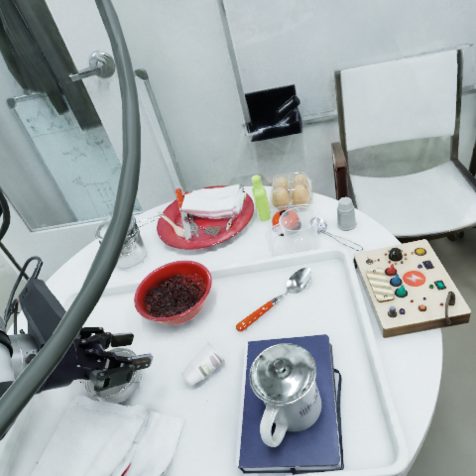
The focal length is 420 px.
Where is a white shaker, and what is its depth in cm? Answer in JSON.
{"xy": [212, 361], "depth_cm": 73.0}
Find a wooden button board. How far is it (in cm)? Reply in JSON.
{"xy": [416, 291], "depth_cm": 76.4}
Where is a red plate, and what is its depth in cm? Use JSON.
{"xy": [175, 240], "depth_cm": 104.3}
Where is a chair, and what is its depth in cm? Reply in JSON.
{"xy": [363, 104], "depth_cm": 162.1}
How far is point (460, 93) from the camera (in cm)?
156.4
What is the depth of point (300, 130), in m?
1.673
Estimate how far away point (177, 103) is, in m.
1.731
